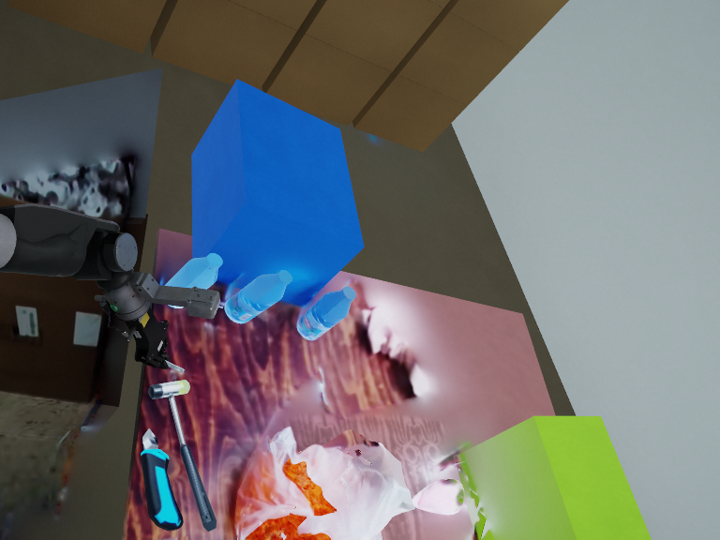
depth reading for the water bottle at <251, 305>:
46.5 inches
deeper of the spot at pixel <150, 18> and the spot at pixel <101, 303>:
the spot at pixel <150, 18>
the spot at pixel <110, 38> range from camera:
100.8 inches
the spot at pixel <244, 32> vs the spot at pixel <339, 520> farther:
the spot at pixel <244, 32>
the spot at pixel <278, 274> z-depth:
44.1 inches
